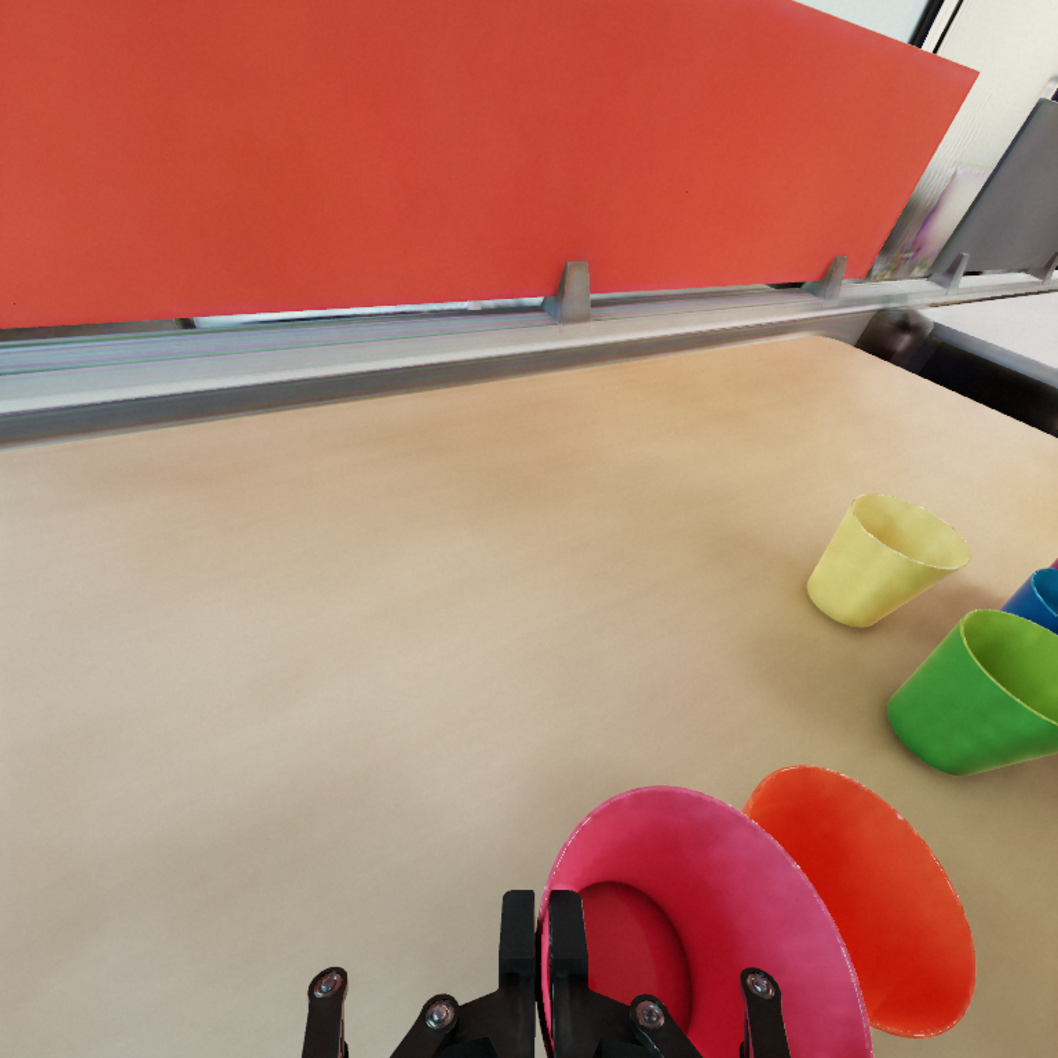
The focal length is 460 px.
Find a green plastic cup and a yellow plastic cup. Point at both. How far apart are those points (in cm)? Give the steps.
Green plastic cup: at (971, 721), depth ≈ 24.7 cm
Yellow plastic cup: at (882, 561), depth ≈ 30.6 cm
Offset in the image plane ≈ 8.1 cm
Depth offset = 30.6 - 24.7 = 5.9 cm
Distance = sqrt(offset in the image plane^2 + depth offset^2) = sqrt(8.1^2 + 5.9^2) = 10.0 cm
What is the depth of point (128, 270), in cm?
38.6
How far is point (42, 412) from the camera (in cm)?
39.0
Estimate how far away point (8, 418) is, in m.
0.381
